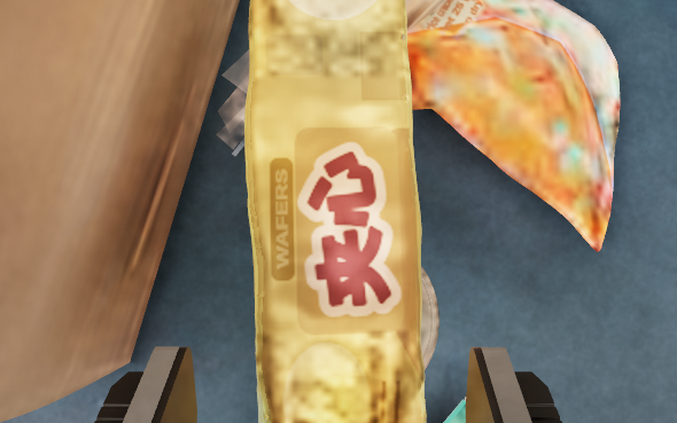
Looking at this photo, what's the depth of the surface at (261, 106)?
Approximately 206mm.
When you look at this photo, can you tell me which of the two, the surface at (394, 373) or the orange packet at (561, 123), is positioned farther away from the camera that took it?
The orange packet at (561, 123).
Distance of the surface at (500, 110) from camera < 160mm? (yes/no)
No.
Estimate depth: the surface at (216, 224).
Approximately 299mm.
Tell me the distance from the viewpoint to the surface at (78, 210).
Approximately 201mm.
